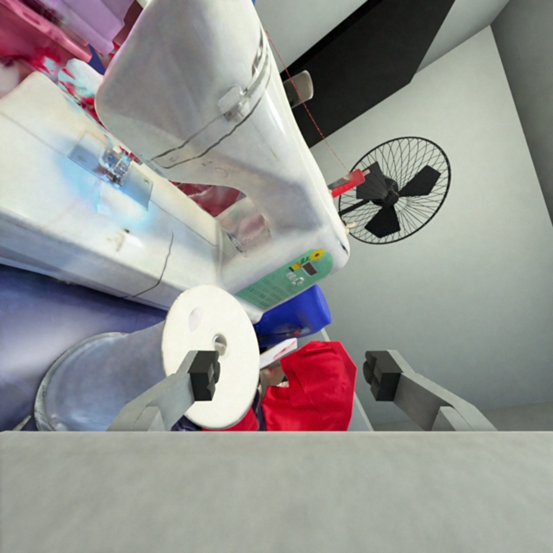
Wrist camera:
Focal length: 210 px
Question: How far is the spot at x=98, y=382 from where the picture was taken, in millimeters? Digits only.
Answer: 184

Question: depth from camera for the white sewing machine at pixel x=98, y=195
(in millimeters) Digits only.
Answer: 219

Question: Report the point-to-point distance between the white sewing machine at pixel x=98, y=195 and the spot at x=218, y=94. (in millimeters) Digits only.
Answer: 167

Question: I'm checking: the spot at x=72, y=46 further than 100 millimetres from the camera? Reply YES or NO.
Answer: YES

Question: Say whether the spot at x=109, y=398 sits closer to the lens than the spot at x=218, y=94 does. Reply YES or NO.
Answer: NO

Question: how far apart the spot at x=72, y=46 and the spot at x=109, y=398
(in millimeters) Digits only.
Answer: 419

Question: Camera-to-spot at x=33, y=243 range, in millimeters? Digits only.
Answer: 183

